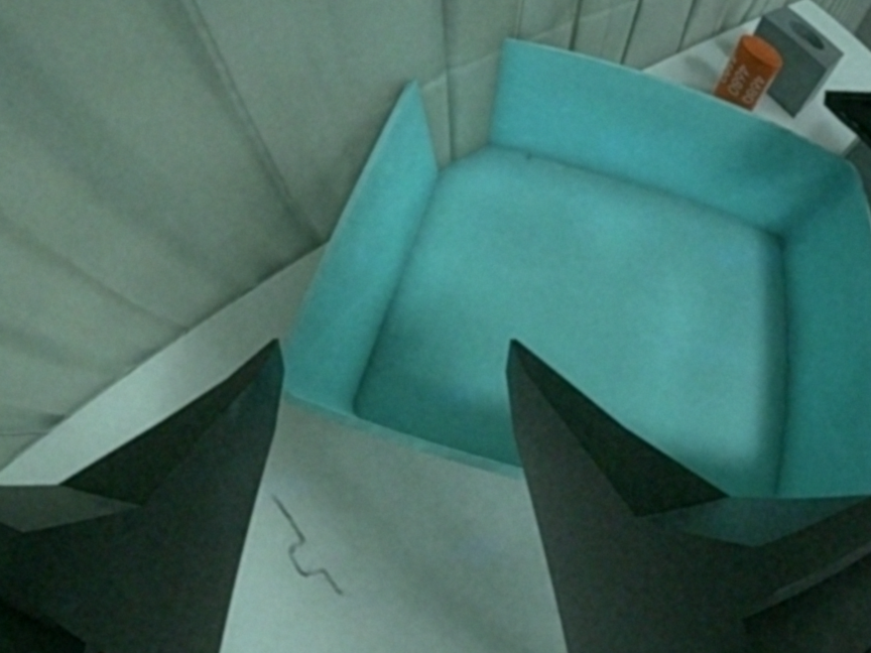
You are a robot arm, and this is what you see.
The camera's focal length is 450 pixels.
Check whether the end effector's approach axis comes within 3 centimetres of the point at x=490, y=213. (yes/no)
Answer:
No.
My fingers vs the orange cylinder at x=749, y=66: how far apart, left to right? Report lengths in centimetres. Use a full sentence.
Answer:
In the left-right direction, the orange cylinder at x=749, y=66 is displaced from the claw by 30.6 centimetres right.
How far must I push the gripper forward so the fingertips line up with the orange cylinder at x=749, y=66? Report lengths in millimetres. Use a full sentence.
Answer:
Moving straight along its axis, the tool tip reaches the level of the orange cylinder at x=749, y=66 after 263 millimetres.
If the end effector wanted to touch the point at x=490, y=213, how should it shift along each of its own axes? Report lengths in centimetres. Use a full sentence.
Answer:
The TCP reaches the point at x=490, y=213 after a tool-frame translation of 6.1 centimetres right, 4.0 centimetres down and 21.4 centimetres forward.
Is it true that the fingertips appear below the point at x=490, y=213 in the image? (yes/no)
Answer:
Yes.
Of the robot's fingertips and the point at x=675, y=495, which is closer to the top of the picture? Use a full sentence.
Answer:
The robot's fingertips are nearer the top of the picture than the point at x=675, y=495.
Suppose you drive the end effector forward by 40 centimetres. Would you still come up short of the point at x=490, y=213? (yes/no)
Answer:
No.
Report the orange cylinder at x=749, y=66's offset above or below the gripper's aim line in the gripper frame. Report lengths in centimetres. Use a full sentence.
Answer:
For the arm to point straight at the orange cylinder at x=749, y=66, its up/down shift in the gripper's frame is 9.9 centimetres up.
